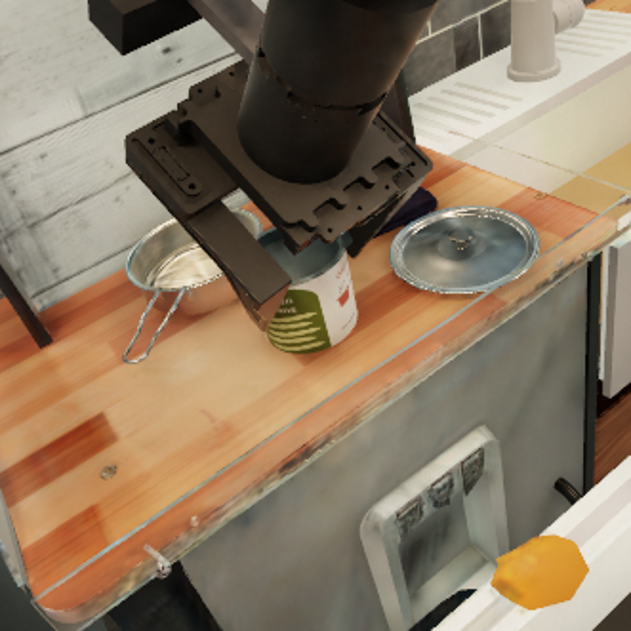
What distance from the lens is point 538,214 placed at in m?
0.440

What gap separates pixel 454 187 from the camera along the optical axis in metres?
0.487

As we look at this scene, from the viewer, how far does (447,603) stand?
0.934ft

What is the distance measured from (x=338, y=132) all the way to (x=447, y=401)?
0.220m

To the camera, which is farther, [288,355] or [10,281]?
[10,281]

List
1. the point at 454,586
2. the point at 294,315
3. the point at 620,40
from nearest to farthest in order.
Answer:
the point at 294,315
the point at 454,586
the point at 620,40

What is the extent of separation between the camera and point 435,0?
20.7 centimetres

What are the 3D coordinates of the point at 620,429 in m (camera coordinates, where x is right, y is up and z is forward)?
(0.280, -0.104, 0.621)

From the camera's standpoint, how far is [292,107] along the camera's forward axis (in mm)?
246

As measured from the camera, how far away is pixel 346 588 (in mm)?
453

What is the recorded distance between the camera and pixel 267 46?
0.770ft

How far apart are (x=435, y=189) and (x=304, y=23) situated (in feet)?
0.969

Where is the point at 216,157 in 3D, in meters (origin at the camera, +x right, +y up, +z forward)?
(-0.045, 0.072, 0.292)

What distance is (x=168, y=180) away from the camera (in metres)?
0.295

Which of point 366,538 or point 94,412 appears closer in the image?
point 94,412

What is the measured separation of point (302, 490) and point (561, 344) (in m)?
0.217

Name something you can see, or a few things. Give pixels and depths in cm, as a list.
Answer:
- silver metal pot (180,262): 49.1 cm
- silver pot lid (454,260): 41.5 cm

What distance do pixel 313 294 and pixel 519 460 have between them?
249 millimetres
